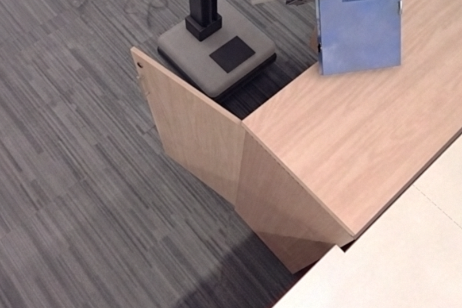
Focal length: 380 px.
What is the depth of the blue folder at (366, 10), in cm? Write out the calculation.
Actual span ≈ 24.4 cm
Endpoints: (315, 13), (402, 8)
Span in pixels = sqrt((402 - 315)^2 + (13 - 8)^2) = 87 px
Distance from the camera = focal length * actual span / span in pixels = 380 * 24.4 / 87 = 106.6 cm
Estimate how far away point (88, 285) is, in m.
1.70
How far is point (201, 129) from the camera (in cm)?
129.5
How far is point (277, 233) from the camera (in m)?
1.48
